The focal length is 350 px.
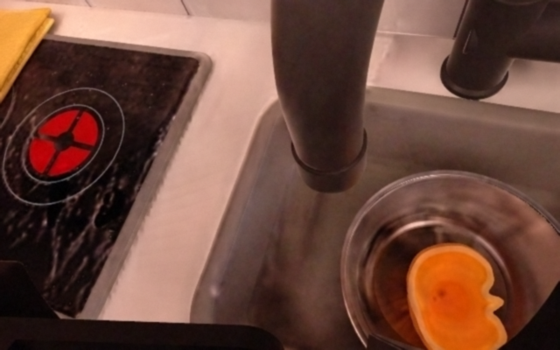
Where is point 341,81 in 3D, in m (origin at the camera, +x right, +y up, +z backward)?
(0.013, 0.019, -0.072)

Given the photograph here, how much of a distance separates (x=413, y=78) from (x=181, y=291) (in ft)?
0.616

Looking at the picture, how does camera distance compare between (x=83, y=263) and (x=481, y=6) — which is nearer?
(x=481, y=6)

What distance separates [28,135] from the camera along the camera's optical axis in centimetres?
25.7

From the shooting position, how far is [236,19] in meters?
0.271

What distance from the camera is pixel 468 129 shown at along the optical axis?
0.207 m

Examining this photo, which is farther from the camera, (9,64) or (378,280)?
(9,64)

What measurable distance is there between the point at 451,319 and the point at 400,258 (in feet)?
0.173

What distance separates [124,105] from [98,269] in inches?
4.49

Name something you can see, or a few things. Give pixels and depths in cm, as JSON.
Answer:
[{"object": "tap spout", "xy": [331, 101], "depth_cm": 7.6}, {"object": "orange food", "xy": [455, 318], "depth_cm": 19.0}]

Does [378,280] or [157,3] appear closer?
[378,280]

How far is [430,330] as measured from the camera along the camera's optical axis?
7.37 inches

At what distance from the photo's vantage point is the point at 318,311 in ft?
0.767

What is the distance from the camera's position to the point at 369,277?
0.235m

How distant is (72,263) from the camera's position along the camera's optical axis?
208mm

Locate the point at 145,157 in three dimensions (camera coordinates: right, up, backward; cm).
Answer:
(-8.7, 1.2, -23.0)

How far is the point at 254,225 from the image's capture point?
8.56 inches

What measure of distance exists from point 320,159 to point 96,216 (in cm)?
17.4
